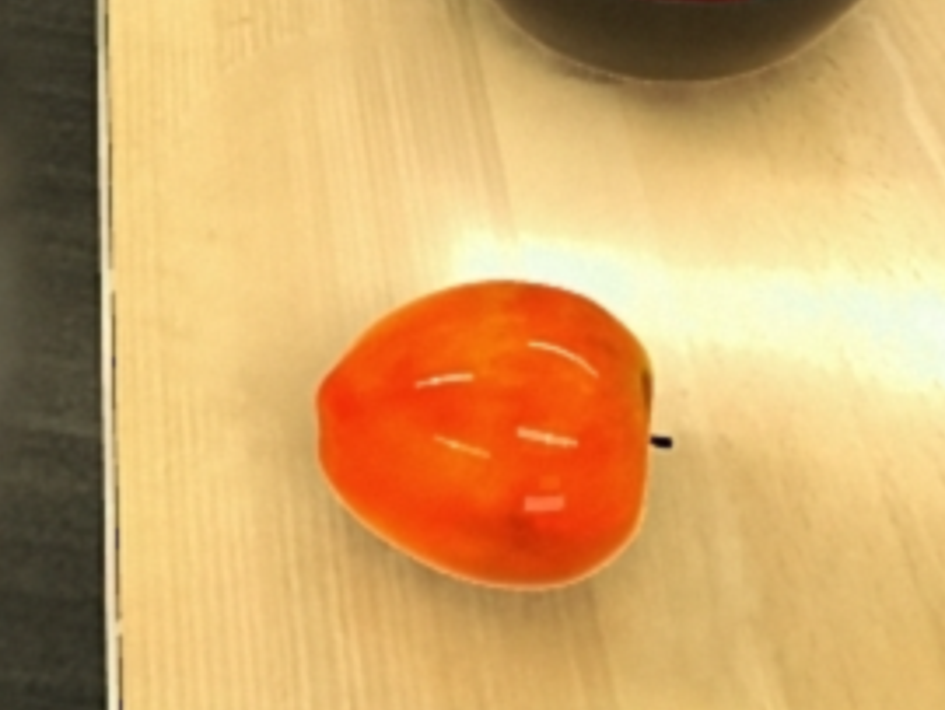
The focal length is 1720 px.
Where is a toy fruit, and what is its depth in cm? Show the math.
Pixel: (435, 389)
Endpoints: (319, 433), (650, 433)
Size in the image = 650 - 319 = 331 px
Actual size ≈ 8.3 cm
Depth = focal length × actual size / size in the image = 1720 × 8.3 / 331 = 43.1 cm
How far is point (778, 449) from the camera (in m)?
0.485
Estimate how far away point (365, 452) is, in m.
0.419
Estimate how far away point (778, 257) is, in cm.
53.0
